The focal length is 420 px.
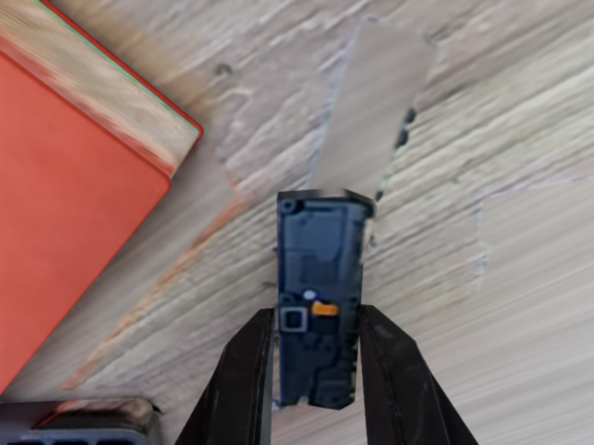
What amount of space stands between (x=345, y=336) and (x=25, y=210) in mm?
78

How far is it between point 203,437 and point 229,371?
0.037 feet

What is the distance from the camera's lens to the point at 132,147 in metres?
0.089

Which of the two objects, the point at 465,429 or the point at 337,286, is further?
the point at 337,286

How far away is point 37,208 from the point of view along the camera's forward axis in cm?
9.1

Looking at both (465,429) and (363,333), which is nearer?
(465,429)

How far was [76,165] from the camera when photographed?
86 mm

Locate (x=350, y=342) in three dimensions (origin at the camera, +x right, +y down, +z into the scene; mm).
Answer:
(13, 30, 106)

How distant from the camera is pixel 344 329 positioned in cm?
10.4

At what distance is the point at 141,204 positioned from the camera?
0.091 meters

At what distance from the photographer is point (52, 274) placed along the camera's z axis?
0.329ft

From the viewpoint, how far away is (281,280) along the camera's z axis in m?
0.097

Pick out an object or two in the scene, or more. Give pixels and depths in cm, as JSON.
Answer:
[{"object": "dark phone module", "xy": [319, 370], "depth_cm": 11.1}]

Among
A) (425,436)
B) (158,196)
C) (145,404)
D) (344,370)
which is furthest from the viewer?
(145,404)

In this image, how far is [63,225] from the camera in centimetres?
9.4

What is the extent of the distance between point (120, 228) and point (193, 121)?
0.040 meters

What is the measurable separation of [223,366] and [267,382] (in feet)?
0.035

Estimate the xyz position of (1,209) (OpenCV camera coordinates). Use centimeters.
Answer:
(-6.4, -0.3, 9.2)
